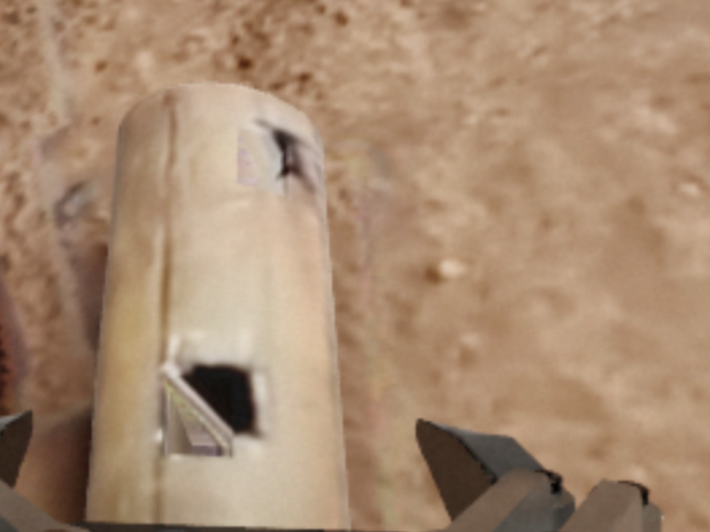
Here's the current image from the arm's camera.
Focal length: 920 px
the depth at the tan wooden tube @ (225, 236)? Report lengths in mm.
Roughly 226 mm.

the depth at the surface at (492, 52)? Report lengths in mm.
That's 327 mm.

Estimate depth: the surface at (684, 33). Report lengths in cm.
32.3 cm or so.

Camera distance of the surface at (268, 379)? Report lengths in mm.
Close to 214 mm.

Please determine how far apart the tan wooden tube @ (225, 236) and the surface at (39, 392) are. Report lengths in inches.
Roughly 3.9 in in a straight line.

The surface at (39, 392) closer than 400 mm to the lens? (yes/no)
yes

